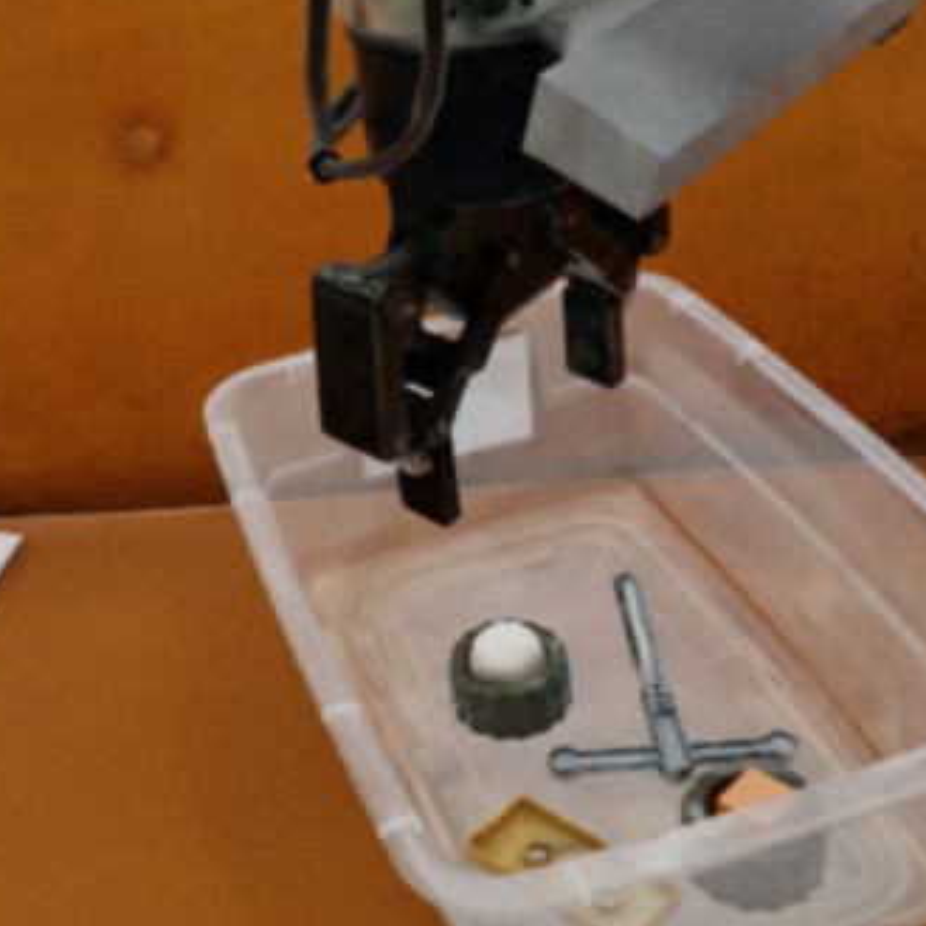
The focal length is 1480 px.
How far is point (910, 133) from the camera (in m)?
0.82
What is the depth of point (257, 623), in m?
0.85
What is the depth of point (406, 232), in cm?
44.6
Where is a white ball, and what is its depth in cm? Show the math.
Position in the image: (510, 665)
Edges: (470, 652), (545, 652)
Size in the image = 545 - 470 = 75 px
Real size ≈ 3.6 cm
Depth = focal length * real size / size in the image = 1480 * 3.6 / 75 = 71.0 cm
